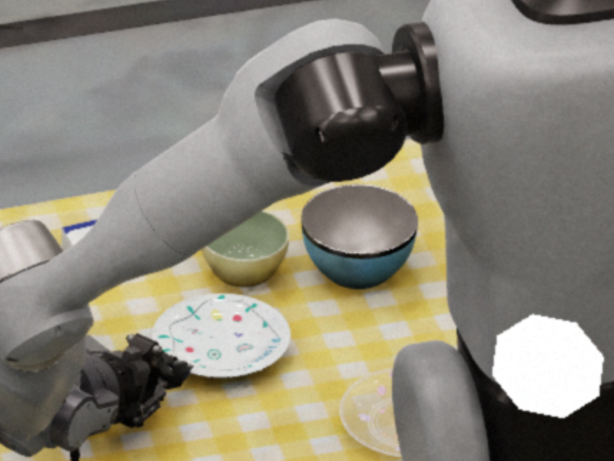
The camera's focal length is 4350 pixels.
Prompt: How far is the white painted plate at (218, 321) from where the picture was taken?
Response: 4.49 m

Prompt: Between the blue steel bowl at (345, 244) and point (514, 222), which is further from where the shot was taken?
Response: the blue steel bowl at (345, 244)

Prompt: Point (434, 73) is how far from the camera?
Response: 3.64 m

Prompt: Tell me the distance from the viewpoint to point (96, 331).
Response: 4.49 m

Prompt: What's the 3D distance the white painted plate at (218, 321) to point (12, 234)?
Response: 0.72 m

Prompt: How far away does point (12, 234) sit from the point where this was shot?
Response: 3.80 m

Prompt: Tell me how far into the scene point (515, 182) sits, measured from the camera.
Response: 3.65 m

